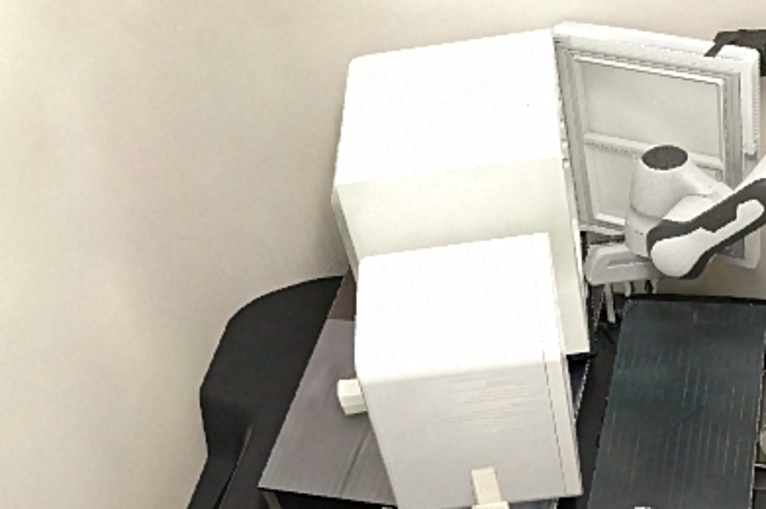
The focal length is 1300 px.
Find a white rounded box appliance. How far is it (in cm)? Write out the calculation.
Pixel: (467, 335)
Opposite edges: (360, 391), (567, 363)
Size in pixels = √((567 - 360)² + (391 - 363)²) = 209 px
Actual size ≈ 29.7 cm
Distance from the camera = focal length × actual size / size in pixels = 1300 × 29.7 / 209 = 184.7 cm
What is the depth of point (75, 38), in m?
2.152
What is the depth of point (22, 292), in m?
2.021
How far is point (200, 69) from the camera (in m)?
2.390
